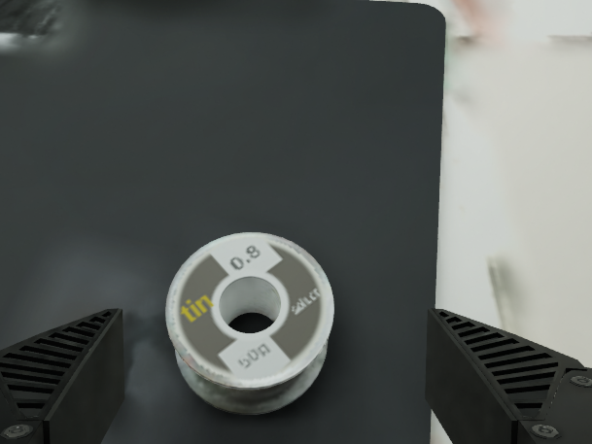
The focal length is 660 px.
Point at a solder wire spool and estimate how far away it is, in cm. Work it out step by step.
Location: (305, 300)
Edge pixels: (249, 232), (249, 414)
Size in pixels = 414 − 232 = 182 px
Real size ≈ 6.3 cm
Depth = focal length × real size ÷ size in pixels = 660 × 6.3 ÷ 182 = 22.8 cm
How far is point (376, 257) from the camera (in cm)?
26.7
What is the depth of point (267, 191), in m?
0.287
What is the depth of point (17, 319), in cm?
25.2
